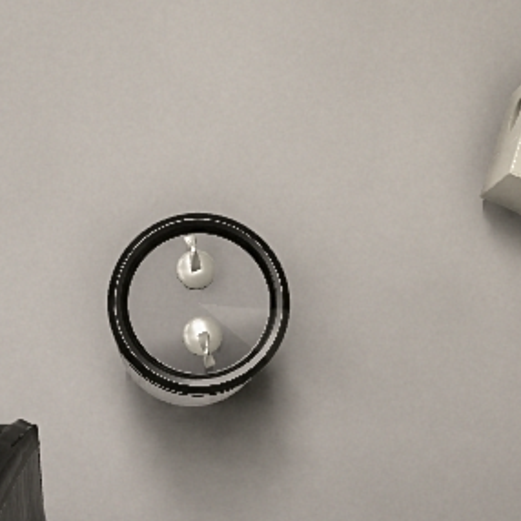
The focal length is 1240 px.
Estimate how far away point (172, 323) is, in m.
0.19
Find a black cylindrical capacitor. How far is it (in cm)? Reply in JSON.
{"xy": [199, 312], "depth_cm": 18.9}
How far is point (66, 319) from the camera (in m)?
0.23
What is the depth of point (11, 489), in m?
0.11
